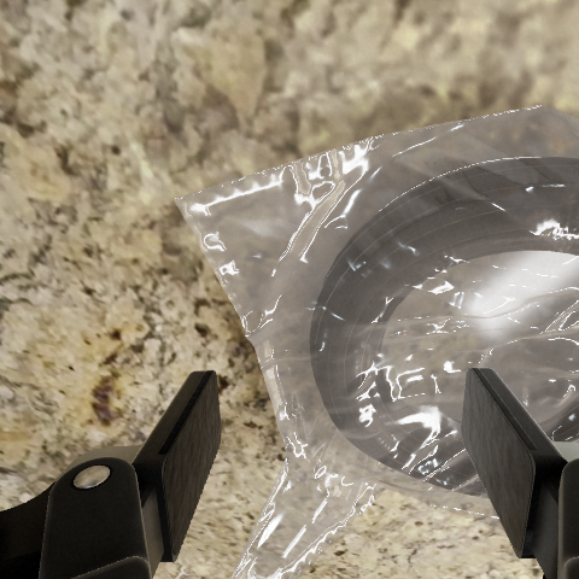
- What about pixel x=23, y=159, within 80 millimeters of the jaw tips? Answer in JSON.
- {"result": false}
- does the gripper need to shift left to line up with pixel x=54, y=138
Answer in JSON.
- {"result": true}
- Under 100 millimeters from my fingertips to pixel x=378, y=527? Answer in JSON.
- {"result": false}
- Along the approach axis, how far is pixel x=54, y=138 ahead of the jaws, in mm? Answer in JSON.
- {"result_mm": 43}
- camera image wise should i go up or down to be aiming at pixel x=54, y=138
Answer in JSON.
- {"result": "up"}
